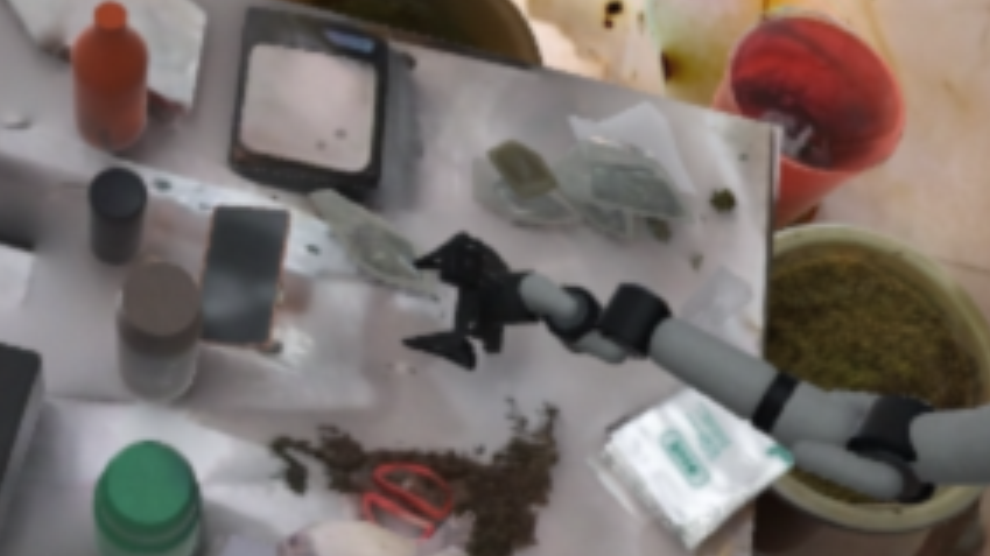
Question: I'm wondering whether the scale located at (316,40) is less wide than 0.079 m.
Answer: no

Question: Guess how far the green flask is from the lens. Reply in plain English.
Answer: About 1.53 m from the camera.

Question: Quick one: depth of the pale green bag located at (365,239)? Reply in plain English.
Answer: 1.84 m.

